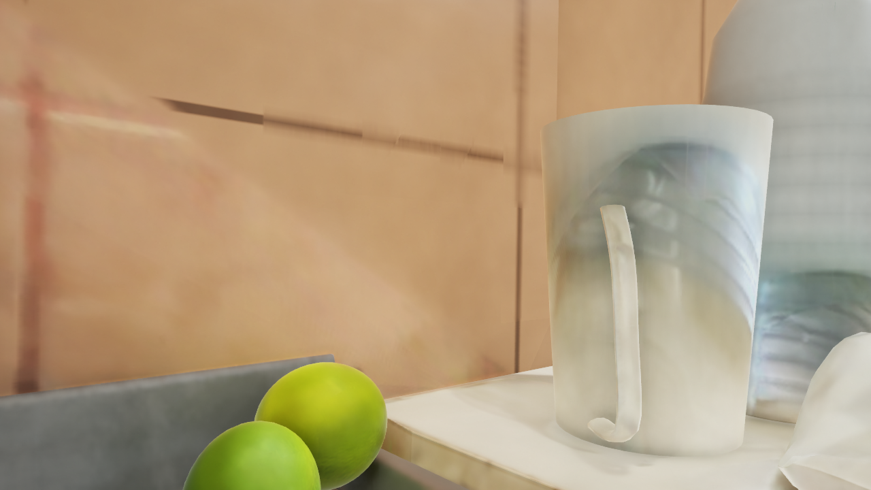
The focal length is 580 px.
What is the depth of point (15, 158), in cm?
26.2
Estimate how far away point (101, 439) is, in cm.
27.9
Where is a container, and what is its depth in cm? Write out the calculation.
Location: (652, 388)
Endpoints: (627, 451), (658, 104)
Span in pixels = sqrt((658 - 627)^2 + (451 - 104)^2) = 348 px
True span: about 17.7 cm
Distance = focal length * true span / span in pixels = 580 * 17.7 / 348 = 29.5 cm
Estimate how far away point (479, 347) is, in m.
0.460
